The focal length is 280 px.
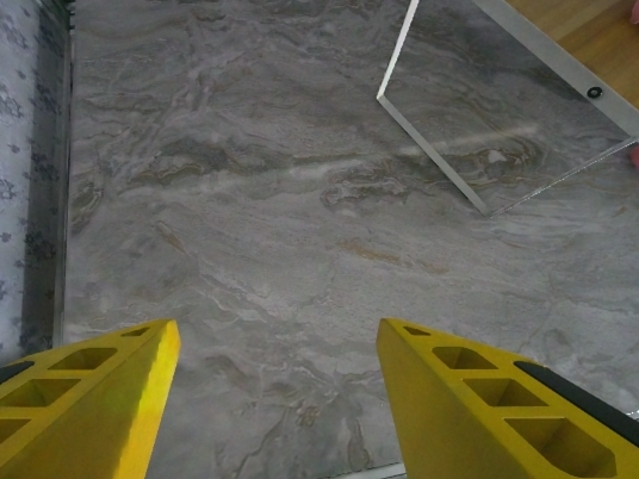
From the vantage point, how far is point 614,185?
0.383 m

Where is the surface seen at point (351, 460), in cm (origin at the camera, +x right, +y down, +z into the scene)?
(2.4, 20.7, 27.3)

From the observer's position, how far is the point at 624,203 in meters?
0.378

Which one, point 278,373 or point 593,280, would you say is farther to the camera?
point 593,280

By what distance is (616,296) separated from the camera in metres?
0.347

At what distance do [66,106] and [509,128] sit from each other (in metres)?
0.632

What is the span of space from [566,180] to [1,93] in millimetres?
693

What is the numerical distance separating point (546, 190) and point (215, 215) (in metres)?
0.396

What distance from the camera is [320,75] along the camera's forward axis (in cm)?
37.9

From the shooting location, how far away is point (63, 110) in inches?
14.76

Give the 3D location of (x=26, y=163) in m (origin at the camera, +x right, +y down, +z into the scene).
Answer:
(-0.376, -0.097, 0.307)

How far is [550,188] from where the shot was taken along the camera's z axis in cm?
37.2

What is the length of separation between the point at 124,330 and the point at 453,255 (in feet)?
1.085

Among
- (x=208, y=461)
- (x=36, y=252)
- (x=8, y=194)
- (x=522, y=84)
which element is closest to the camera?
(x=208, y=461)

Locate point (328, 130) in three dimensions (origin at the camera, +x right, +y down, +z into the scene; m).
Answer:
(0.005, -0.141, 0.359)

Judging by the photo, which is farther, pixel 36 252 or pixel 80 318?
pixel 36 252

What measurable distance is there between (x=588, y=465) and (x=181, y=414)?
309 millimetres

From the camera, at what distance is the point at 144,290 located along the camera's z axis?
28.4 centimetres

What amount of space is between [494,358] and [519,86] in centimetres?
46.6

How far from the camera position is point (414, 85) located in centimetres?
39.1

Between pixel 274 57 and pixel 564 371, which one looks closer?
pixel 564 371

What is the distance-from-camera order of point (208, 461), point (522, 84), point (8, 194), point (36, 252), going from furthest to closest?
1. point (522, 84)
2. point (36, 252)
3. point (8, 194)
4. point (208, 461)

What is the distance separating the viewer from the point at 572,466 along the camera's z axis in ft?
0.171
